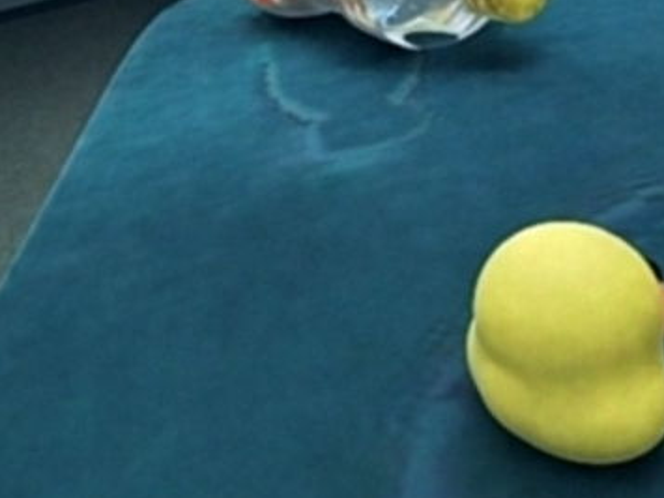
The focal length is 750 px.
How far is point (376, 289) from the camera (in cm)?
17.4
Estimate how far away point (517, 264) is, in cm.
11.3
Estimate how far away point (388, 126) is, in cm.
25.8
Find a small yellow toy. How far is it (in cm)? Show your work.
Position in the image: (580, 336)
Edges: (558, 456), (593, 226)
Span in pixels = sqrt((593 - 558)^2 + (456 - 226)^2) = 233 px
True span: about 3.5 cm
Depth = focal length * true span / span in pixels = 750 * 3.5 / 233 = 11.3 cm
